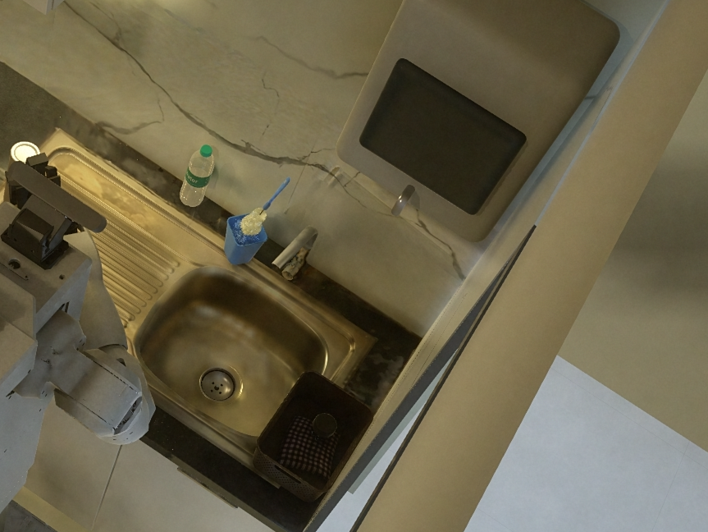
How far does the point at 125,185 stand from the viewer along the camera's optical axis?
302.3 centimetres

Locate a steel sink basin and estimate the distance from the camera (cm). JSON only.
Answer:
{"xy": [269, 336], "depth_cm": 309.2}

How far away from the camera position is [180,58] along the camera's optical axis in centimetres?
276.5

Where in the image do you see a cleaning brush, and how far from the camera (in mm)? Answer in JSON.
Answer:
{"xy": [252, 220], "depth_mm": 2845}

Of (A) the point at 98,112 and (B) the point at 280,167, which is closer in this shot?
(B) the point at 280,167

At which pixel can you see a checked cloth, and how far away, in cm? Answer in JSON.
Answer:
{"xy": [306, 456], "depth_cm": 276.4}

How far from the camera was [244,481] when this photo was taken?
271.8 cm

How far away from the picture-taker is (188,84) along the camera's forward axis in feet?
9.22

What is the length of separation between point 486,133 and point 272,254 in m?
1.01

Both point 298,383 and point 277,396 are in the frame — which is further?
point 277,396

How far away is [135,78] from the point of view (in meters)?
2.89

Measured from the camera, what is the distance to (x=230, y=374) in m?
3.06

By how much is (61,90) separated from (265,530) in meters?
1.18

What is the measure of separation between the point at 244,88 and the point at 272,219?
0.40 metres

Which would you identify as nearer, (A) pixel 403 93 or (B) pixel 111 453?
(A) pixel 403 93

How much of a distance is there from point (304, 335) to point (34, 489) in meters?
0.92

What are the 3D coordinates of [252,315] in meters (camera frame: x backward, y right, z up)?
(-3.071, -0.249, -0.122)

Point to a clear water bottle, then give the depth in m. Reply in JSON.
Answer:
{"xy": [191, 194], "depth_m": 2.995}

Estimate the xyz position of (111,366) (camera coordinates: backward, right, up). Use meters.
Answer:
(-2.027, -0.395, -0.163)

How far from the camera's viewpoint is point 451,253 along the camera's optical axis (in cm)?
277.4

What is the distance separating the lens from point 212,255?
3002 mm
